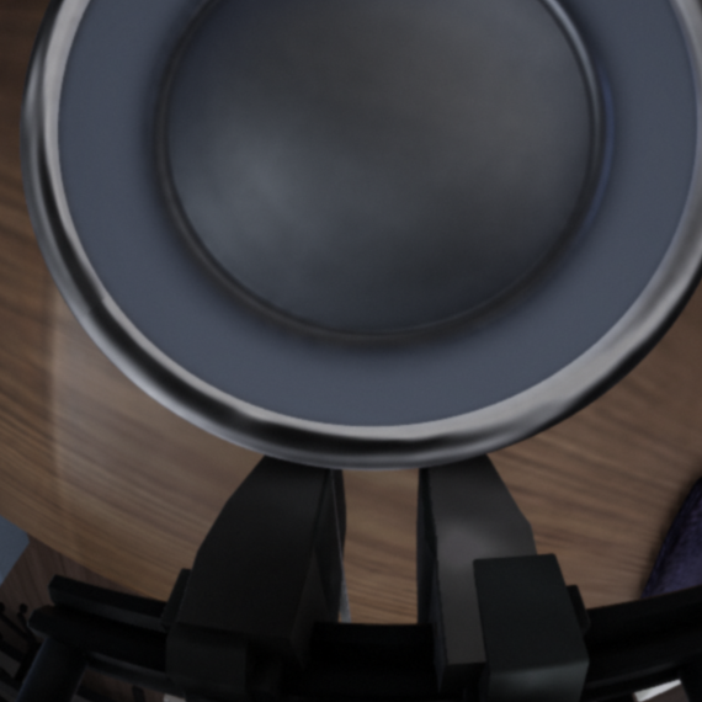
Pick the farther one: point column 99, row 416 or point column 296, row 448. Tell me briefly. Probably point column 99, row 416.
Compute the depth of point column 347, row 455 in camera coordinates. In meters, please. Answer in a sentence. The camera is 0.061 meters from point column 347, row 455.
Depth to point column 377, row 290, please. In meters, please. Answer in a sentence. That's 0.081 meters.
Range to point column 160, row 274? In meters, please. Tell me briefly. 0.071 meters, roughly.
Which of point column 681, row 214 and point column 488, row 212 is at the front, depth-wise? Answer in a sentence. That would be point column 681, row 214.
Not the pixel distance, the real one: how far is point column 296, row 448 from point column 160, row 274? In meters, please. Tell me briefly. Just about 0.038 meters.
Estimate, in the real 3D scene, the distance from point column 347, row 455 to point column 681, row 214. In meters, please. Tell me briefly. 0.058 meters or so.
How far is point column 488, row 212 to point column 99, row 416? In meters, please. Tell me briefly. Approximately 0.141 meters.
